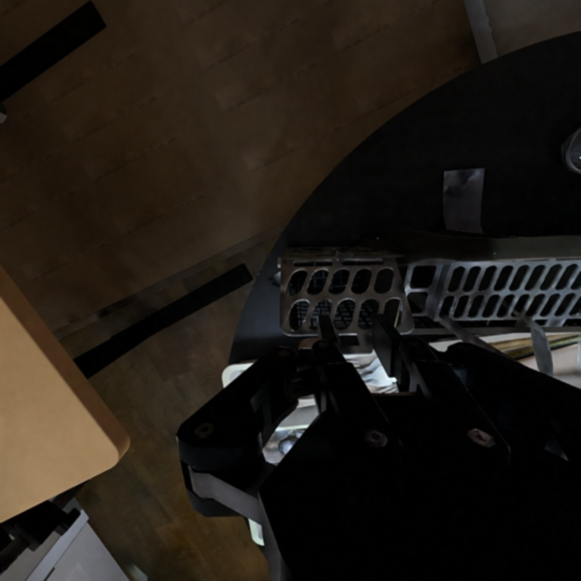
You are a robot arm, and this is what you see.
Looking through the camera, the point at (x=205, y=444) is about 7.2 cm away.
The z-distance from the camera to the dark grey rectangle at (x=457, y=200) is 33.8 cm.
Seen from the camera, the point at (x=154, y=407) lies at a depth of 122.8 cm.
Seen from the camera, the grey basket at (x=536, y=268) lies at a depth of 28.5 cm.
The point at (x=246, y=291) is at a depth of 111.4 cm.
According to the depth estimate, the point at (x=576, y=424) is 7.4 cm from the camera.
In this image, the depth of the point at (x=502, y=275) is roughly 22.1 cm.
